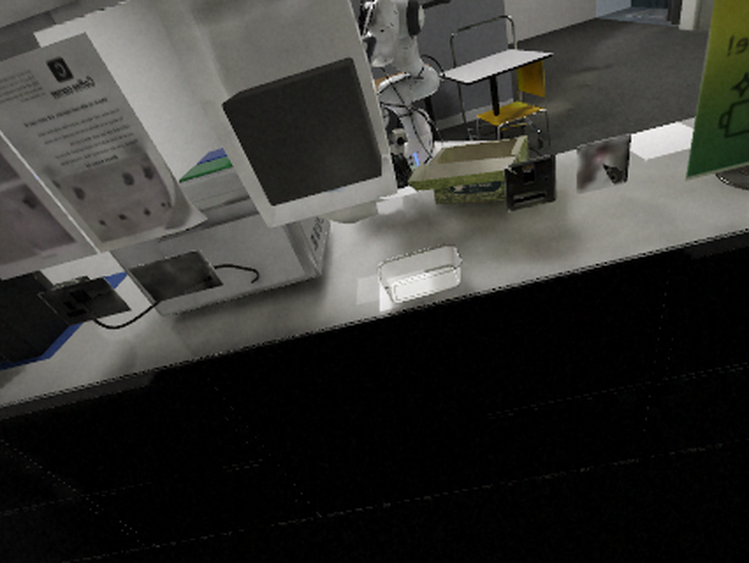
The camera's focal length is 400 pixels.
<question>What's the overall length of the clear food box at (438, 266)? Answer in a sentence.</question>
<answer>Taking its longest dimension, the clear food box at (438, 266) measures about 18.3 centimetres.</answer>
<question>What is the depth value of the clear food box at (438, 266)? Answer in a sentence.</question>
<answer>The distance from the camera to the clear food box at (438, 266) is 92.2 centimetres.</answer>
